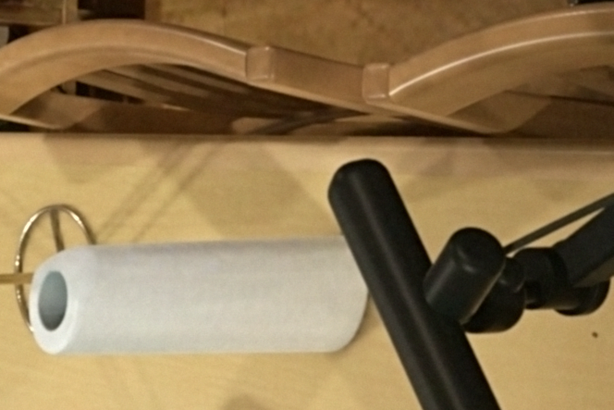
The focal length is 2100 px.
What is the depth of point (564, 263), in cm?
104.8
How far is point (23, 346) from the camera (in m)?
2.02
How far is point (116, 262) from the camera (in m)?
1.49
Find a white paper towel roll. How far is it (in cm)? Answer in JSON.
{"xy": [260, 296], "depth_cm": 157.0}
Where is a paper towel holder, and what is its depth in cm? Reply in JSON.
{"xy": [5, 278], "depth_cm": 190.5}
